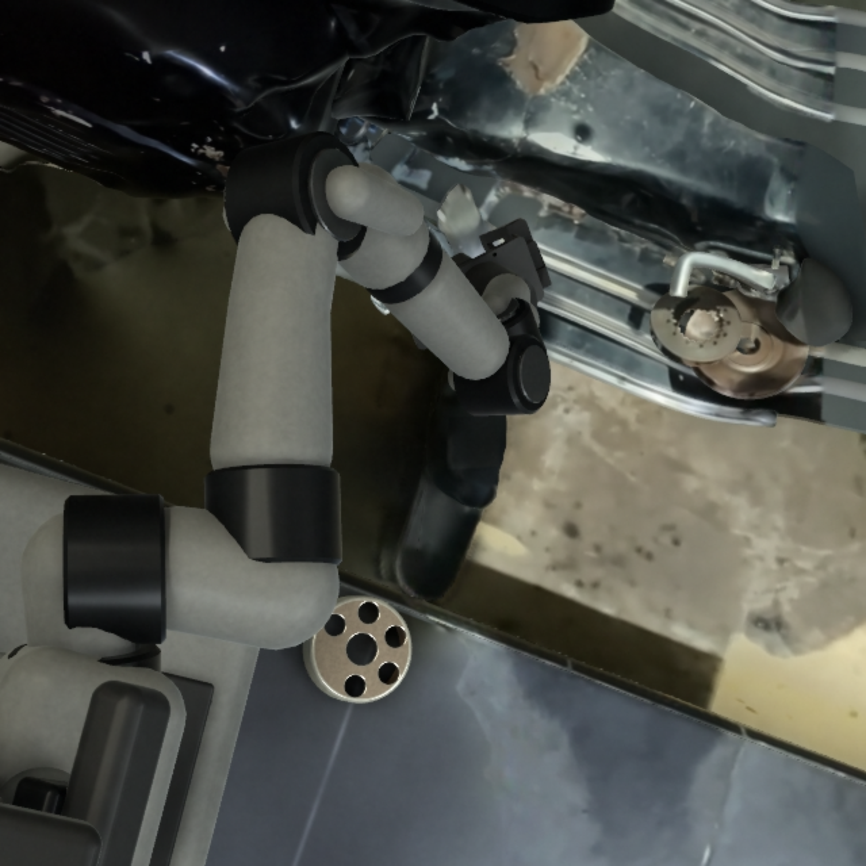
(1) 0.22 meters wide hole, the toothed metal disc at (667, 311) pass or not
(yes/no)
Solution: Yes
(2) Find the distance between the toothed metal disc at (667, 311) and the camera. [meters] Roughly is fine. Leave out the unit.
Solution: 1.8
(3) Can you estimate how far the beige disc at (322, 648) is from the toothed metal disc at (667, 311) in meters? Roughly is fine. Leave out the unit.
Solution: 0.5
